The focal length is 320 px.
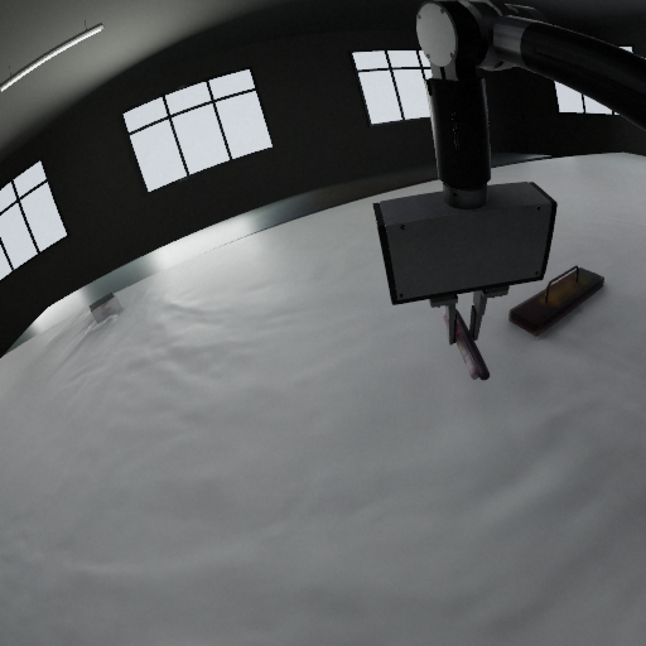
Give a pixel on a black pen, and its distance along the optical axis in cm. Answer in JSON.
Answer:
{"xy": [468, 338], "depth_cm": 33.0}

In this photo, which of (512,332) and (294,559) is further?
(512,332)

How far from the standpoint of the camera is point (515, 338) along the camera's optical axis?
1.298ft

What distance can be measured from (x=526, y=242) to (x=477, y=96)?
5.09 inches

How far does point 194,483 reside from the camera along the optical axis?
325mm

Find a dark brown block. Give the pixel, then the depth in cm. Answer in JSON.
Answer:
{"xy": [587, 283], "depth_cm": 41.3}

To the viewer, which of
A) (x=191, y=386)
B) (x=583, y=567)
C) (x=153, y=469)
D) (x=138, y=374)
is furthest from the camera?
(x=138, y=374)

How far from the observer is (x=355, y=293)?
2.072ft

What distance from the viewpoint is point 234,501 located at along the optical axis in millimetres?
298

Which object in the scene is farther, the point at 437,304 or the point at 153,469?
the point at 153,469

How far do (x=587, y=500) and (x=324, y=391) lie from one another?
1.097ft

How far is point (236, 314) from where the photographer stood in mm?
696

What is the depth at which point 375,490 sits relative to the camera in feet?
0.905

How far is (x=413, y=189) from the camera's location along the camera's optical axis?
1.445 meters

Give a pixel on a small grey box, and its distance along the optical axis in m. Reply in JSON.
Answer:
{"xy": [100, 314], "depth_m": 0.969}

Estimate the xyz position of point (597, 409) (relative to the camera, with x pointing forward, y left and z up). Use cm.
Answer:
(25.5, -30.6, -9.6)

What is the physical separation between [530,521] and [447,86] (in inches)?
13.17

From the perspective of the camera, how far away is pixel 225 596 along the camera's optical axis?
201mm

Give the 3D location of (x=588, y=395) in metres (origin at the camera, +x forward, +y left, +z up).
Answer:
(0.275, -0.307, -0.084)

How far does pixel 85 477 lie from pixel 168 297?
0.699 meters
